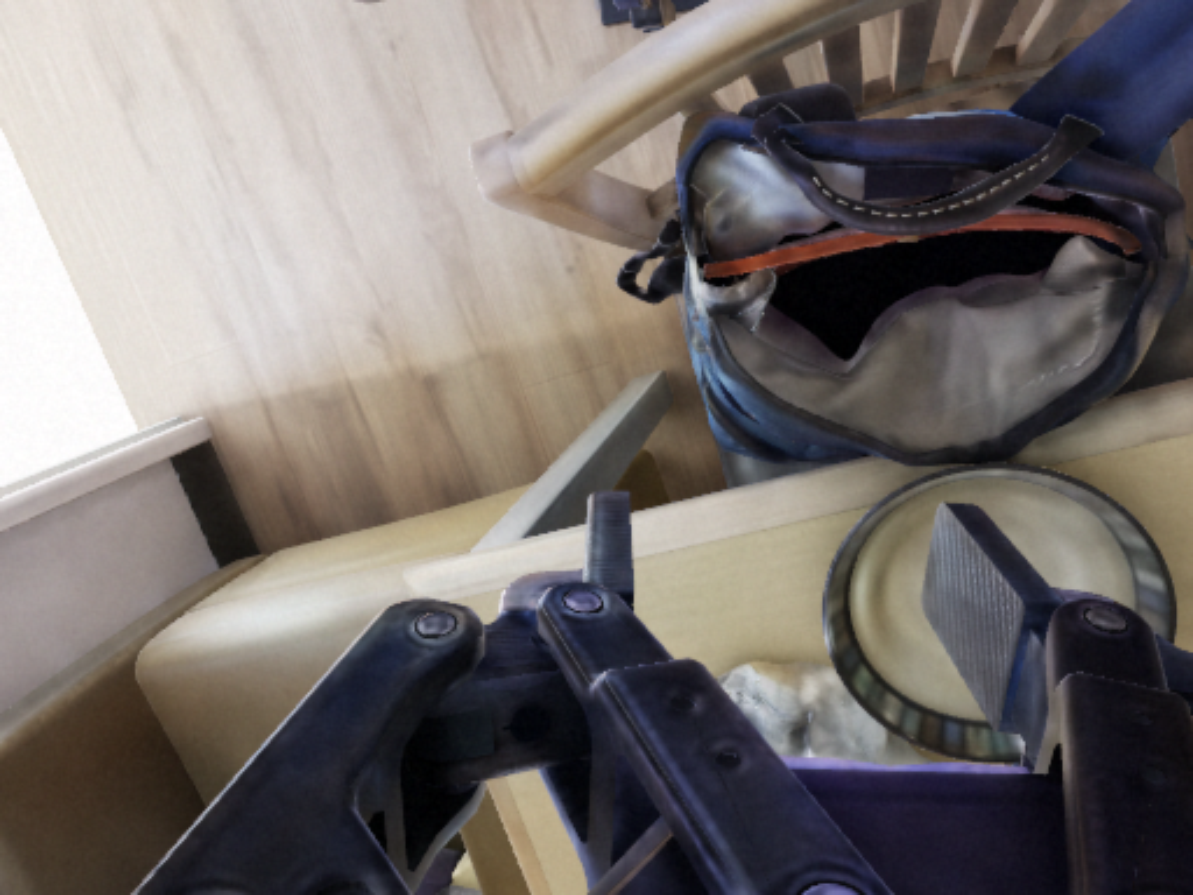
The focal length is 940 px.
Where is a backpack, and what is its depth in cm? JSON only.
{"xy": [842, 264], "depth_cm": 77.5}
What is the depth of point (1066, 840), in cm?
8.8
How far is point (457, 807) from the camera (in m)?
0.119
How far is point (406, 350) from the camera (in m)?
1.522
